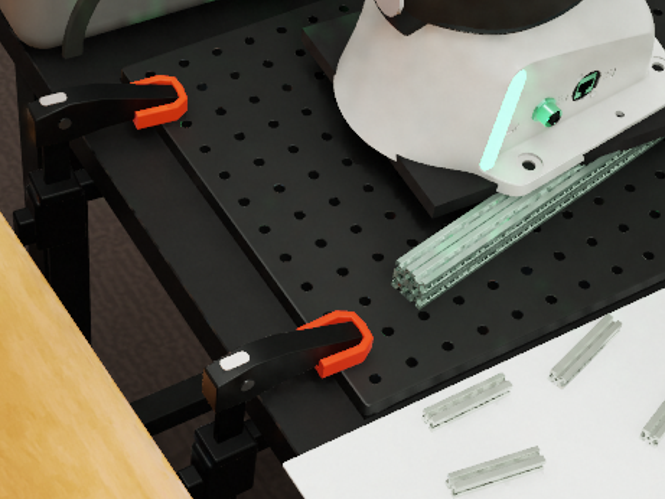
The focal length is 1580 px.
(1) Find the distance between the spot at (570, 64) and the clamp at pixel (209, 476). Report lengths in cm. No need to be exact. Format: JSON
Solution: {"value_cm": 32}
(2) Measure the spot at (98, 394) to the spot at (3, 130), straight line. Report lengths in cm. No need to be exact. Format: JSON
Solution: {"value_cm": 120}
(3) What distance is the spot at (589, 456) from the camera at? Report lengths in cm. No need to be exact. Format: JSON
Solution: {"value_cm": 89}
(4) The spot at (361, 326) — depth? Report lengths in cm. No need to be exact. Format: JSON
Solution: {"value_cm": 90}
